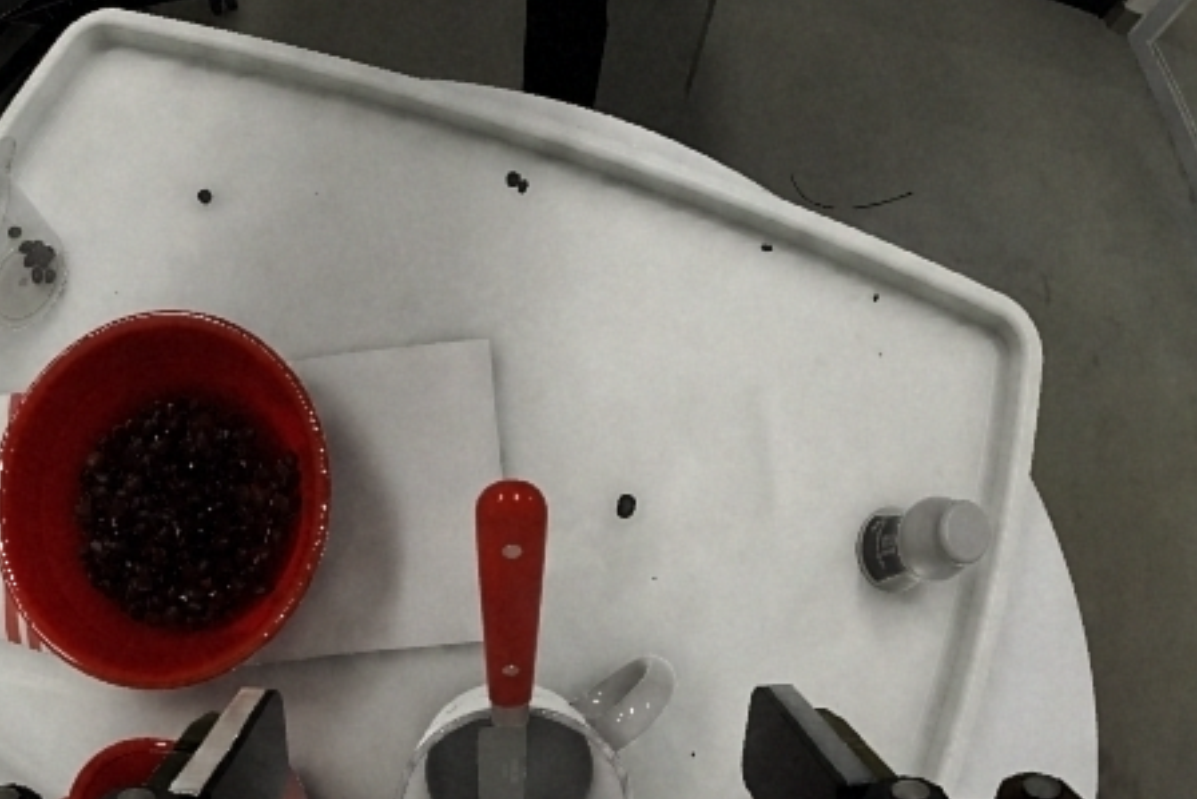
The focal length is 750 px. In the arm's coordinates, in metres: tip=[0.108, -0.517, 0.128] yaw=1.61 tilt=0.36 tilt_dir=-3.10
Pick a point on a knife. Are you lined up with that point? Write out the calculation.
Knife: at (508, 618)
Where the gripper would land: (509, 681)
Error right in the image ~ 0.000 m
Error up in the image ~ 0.019 m
Image right, in the arm's axes = (cos(yaw), sin(yaw)) = (cos(1.61), sin(1.61)) = (-0.039, 0.999)
Image up, in the arm's axes = (-sin(yaw), cos(yaw)) = (-0.999, -0.039)
Move = error right * image right + error up * image up = 0.000 * (-0.039, 0.999) + 0.019 * (-0.999, -0.039) = (-0.019, -0.001) m
Target = tip + move = (0.108, -0.517) + (-0.019, -0.001) = (0.089, -0.518) m
Distance to move = sqrt((-0.019)**2 + (-0.001)**2) = 0.019 m
Lined up (within 0.02 m)? 0.019 < 0.02, so yes
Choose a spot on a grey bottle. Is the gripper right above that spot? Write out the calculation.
Grey bottle: at (952, 538)
Where the gripper would land: (509, 681)
Error right in the image ~ 0.189 m
Error up in the image ~ 0.040 m
Image right, in the arm's axes = (cos(yaw), sin(yaw)) = (cos(1.61), sin(1.61)) = (-0.039, 0.999)
Image up, in the arm's axes = (-sin(yaw), cos(yaw)) = (-0.999, -0.039)
Move = error right * image right + error up * image up = 0.189 * (-0.039, 0.999) + 0.040 * (-0.999, -0.039) = (-0.047, 0.187) m
Target = tip + move = (0.108, -0.517) + (-0.047, 0.187) = (0.061, -0.330) m
Distance to move = sqrt((-0.047)**2 + 0.187**2) = 0.193 m
Lined up (within 0.02 m)? 0.193 >= 0.02, so no
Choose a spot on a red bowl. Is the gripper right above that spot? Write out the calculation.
Red bowl: at (220, 348)
Where the gripper would land: (509, 681)
Error right in the image ~ -0.126 m
Error up in the image ~ 0.131 m
Image right, in the arm's axes = (cos(yaw), sin(yaw)) = (cos(1.61), sin(1.61)) = (-0.039, 0.999)
Image up, in the arm's axes = (-sin(yaw), cos(yaw)) = (-0.999, -0.039)
Move = error right * image right + error up * image up = -0.126 * (-0.039, 0.999) + 0.131 * (-0.999, -0.039) = (-0.126, -0.131) m
Target = tip + move = (0.108, -0.517) + (-0.126, -0.131) = (-0.018, -0.648) m
Distance to move = sqrt((-0.126)**2 + (-0.131)**2) = 0.182 m
Lined up (within 0.02 m)? 0.182 >= 0.02, so no
